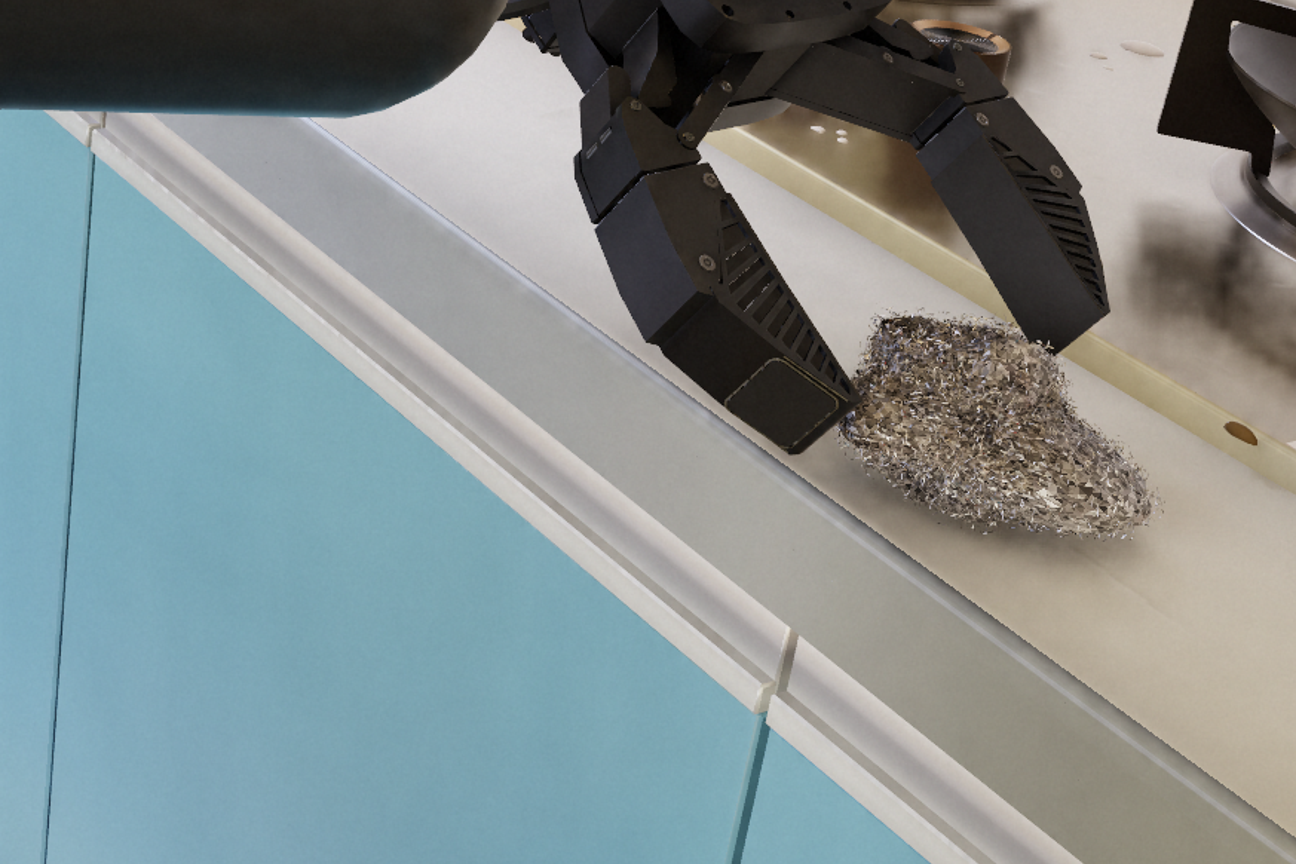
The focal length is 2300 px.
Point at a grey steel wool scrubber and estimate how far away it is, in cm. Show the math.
Pixel: (999, 456)
Opposite edges: (977, 522), (1034, 341)
Apparent size = sqrt((1034 - 977)^2 + (522 - 341)^2) = 190 px
True size: about 5.1 cm
Distance = focal length * true size / apparent size = 2300 * 5.1 / 190 = 61.7 cm
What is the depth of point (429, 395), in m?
0.833
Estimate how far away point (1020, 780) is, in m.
0.566
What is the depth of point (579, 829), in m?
0.786
